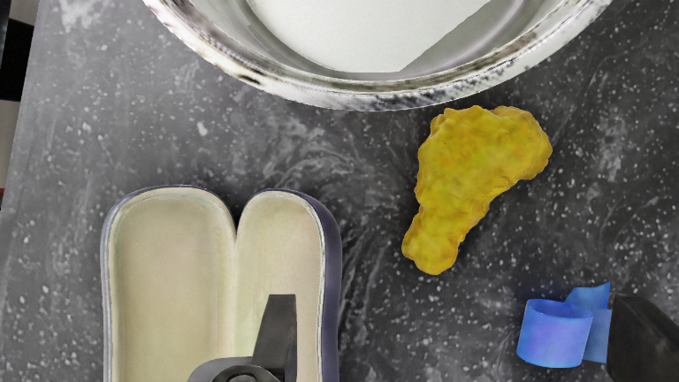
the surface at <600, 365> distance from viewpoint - 291 mm
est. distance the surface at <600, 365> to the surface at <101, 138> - 250 mm
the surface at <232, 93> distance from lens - 298 mm
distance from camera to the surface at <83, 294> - 311 mm
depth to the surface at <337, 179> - 296 mm
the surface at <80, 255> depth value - 310 mm
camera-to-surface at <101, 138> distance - 306 mm
